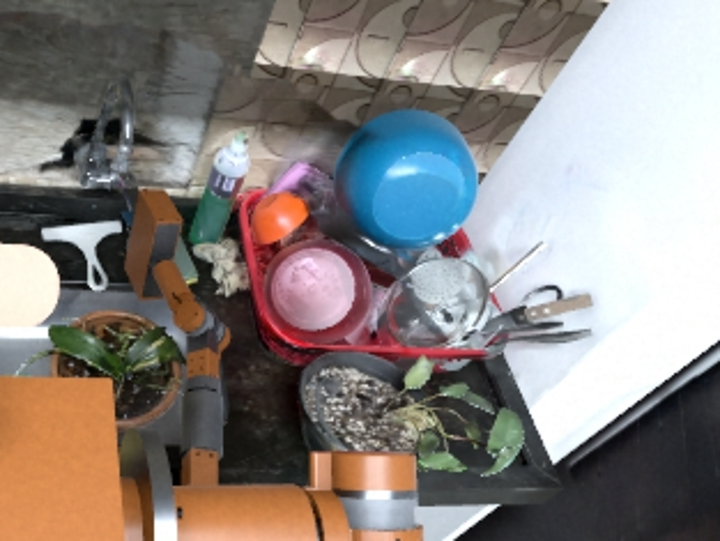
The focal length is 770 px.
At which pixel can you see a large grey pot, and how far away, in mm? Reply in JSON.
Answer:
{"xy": [334, 397], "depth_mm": 1241}

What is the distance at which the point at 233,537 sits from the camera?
1.812 ft

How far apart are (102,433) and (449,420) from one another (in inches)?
38.32

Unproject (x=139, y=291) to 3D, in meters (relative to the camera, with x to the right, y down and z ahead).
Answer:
(-0.355, 0.033, 1.200)

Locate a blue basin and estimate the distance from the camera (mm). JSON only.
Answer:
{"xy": [380, 173], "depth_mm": 1232}

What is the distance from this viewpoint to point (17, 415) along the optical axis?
48.0 cm

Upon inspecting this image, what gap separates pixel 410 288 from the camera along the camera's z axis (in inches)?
52.45

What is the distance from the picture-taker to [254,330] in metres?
1.359

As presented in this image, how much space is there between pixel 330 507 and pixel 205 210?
2.809 ft

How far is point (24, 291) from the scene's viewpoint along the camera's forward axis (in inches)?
14.11

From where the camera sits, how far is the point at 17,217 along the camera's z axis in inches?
51.36

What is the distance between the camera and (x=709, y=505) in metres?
1.473

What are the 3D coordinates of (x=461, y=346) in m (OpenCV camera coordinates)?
(0.161, 0.133, 1.406)

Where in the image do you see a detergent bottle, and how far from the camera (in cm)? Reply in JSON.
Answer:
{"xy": [212, 219], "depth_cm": 137.9}

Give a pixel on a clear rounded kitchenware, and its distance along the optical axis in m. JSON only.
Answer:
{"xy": [452, 298], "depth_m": 1.363}

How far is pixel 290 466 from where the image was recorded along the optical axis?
1.211 metres
